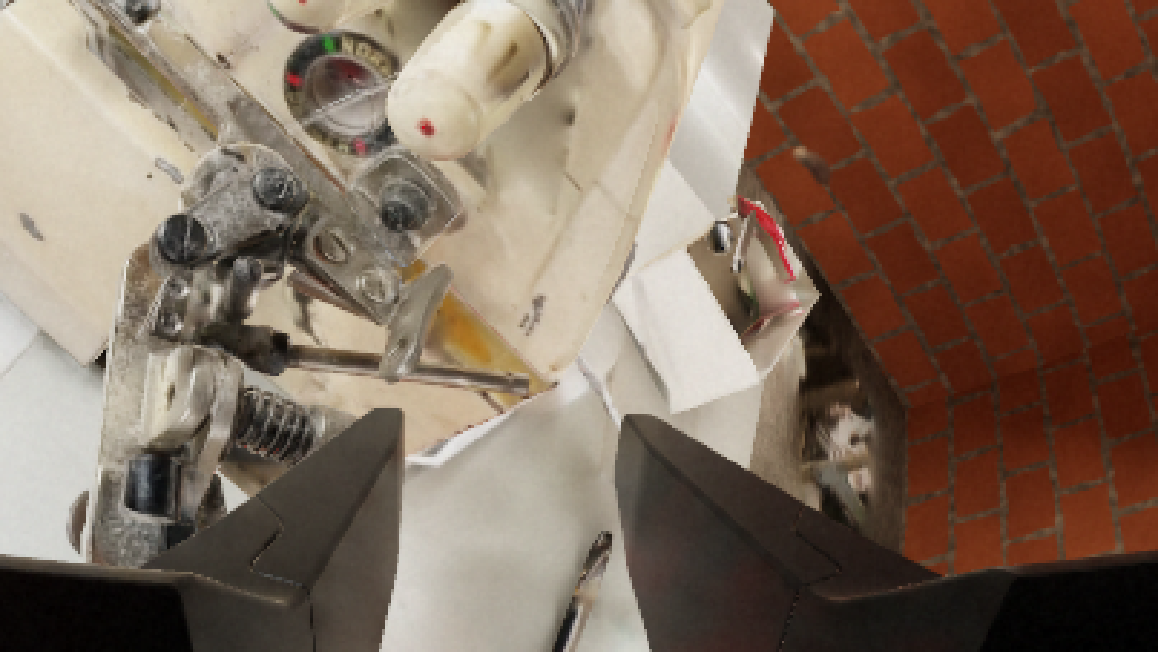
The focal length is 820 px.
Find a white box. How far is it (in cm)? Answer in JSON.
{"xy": [682, 320], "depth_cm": 42.5}
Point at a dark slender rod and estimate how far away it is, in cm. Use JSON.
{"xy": [593, 570], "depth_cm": 35.9}
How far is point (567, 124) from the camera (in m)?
0.16
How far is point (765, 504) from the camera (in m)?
0.08
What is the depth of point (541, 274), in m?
0.18
